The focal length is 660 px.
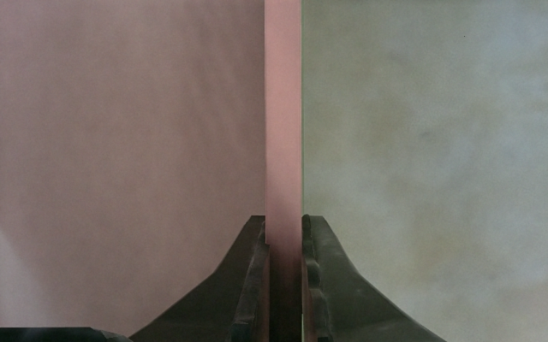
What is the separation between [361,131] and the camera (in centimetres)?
25.4

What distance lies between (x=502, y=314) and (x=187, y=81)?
0.494 ft

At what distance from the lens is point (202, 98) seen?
20.3 cm

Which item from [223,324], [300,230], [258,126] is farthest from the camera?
[258,126]

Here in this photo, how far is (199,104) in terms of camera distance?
7.98 inches

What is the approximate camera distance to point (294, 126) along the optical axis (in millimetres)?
117

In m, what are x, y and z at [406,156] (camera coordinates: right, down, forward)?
(0.051, -0.005, 0.253)

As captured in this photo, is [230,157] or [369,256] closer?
[230,157]

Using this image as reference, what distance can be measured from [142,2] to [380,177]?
4.35 inches

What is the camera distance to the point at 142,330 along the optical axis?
81 mm

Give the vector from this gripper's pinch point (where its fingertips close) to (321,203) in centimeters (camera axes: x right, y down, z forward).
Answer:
(1.6, 0.4, 11.8)

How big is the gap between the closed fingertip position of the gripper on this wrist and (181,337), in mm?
63

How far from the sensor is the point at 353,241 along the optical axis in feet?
0.84

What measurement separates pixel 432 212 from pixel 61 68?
0.474 feet

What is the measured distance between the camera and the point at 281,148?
118 mm

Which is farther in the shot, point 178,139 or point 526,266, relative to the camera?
point 526,266

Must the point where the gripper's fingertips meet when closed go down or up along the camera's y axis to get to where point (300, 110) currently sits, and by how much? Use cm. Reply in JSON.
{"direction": "up", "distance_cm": 1.9}

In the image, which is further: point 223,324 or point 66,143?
point 66,143

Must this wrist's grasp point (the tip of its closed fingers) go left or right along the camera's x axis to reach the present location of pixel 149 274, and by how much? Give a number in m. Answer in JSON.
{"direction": "left", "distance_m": 0.041}

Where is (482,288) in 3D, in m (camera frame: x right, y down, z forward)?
(0.080, 0.045, 0.255)

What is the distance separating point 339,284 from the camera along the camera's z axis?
9.8cm

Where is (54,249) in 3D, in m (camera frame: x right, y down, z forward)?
(-0.069, 0.025, 0.207)

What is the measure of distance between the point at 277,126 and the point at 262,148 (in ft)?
0.28

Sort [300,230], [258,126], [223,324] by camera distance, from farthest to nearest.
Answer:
[258,126]
[300,230]
[223,324]

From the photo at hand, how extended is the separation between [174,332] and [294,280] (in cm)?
4.1

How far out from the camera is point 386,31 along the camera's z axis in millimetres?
250

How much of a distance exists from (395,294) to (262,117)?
10.0cm
